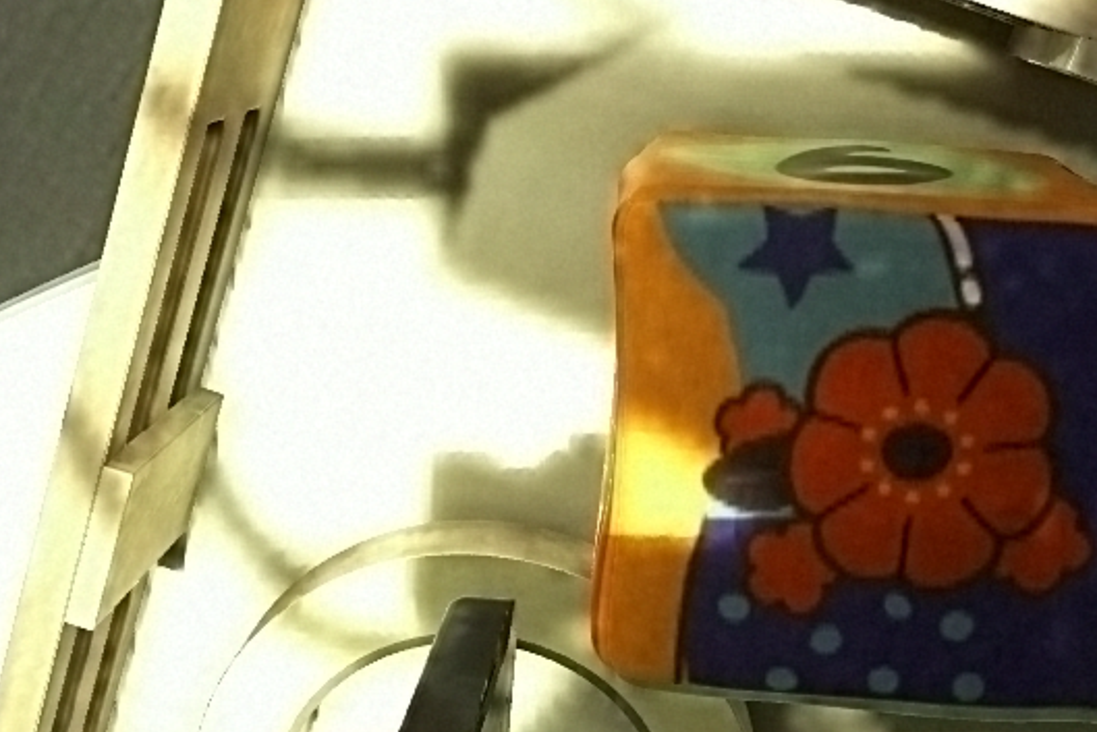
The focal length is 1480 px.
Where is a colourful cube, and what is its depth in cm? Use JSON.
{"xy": [919, 380], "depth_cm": 20.3}
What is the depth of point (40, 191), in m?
1.036
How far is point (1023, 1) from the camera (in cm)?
21.8
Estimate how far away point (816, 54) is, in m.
0.269
